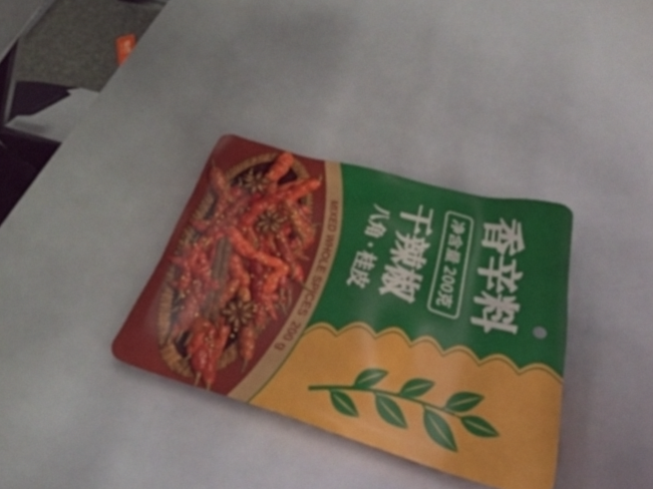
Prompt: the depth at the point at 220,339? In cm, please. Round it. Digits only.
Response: 23

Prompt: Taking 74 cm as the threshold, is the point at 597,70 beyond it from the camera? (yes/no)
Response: No.

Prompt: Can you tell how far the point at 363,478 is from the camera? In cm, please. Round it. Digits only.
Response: 22

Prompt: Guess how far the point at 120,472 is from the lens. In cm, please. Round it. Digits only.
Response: 21

